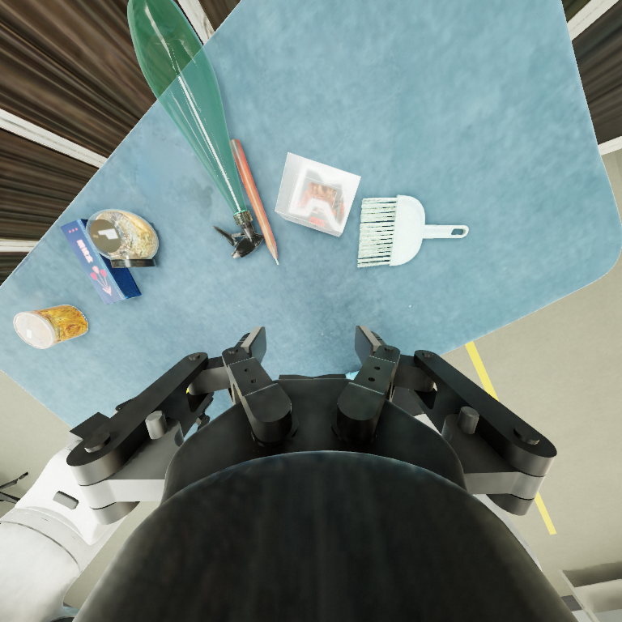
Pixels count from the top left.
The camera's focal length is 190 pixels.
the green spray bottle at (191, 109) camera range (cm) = 26
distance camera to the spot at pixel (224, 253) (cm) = 39
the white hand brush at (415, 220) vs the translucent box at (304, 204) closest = translucent box
